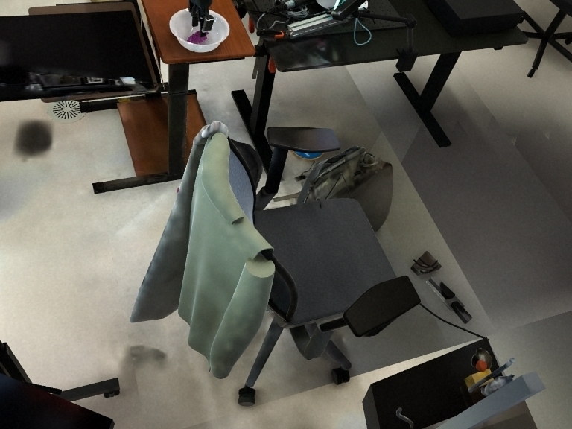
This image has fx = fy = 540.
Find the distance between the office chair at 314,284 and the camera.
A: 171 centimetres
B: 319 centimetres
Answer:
A
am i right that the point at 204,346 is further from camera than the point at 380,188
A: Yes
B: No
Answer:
B
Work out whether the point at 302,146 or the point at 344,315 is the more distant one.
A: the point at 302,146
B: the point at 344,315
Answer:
A
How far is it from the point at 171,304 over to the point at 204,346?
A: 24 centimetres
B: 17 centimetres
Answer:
A
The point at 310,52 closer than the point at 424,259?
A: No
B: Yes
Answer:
B
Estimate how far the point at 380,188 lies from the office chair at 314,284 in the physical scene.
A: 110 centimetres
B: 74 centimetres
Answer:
B
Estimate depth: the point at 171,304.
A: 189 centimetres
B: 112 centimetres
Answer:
A
